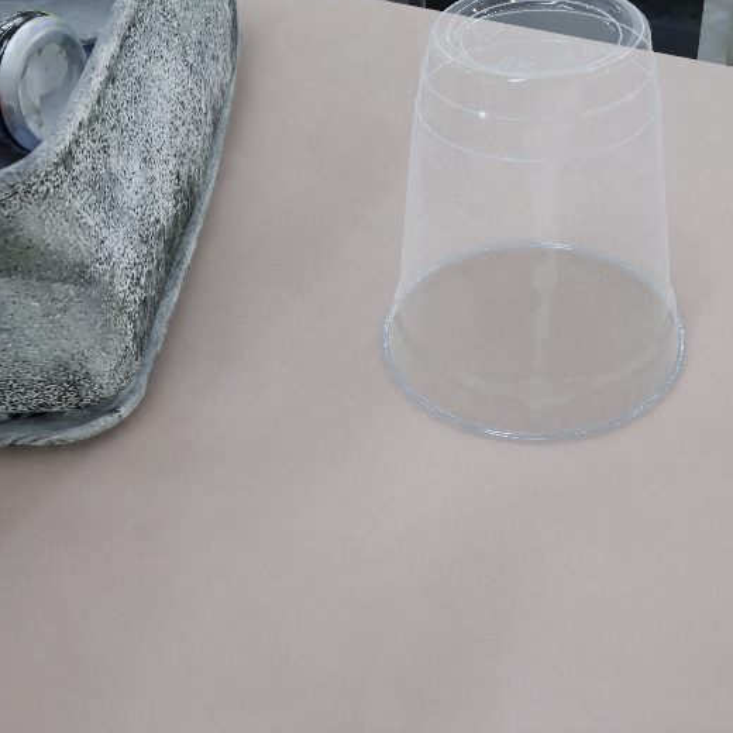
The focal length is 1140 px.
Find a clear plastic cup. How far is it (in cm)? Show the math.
Pixel: (475, 324)
Edge pixels: (404, 211), (666, 211)
Span in the image = 666 - 404 = 262 px
Actual span ~ 7.1 cm
Distance from the camera = focal length * actual span / span in the image = 1140 * 7.1 / 262 = 30.9 cm
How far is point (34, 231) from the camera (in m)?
0.300
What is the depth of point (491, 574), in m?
0.292
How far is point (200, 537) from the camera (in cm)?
31.1
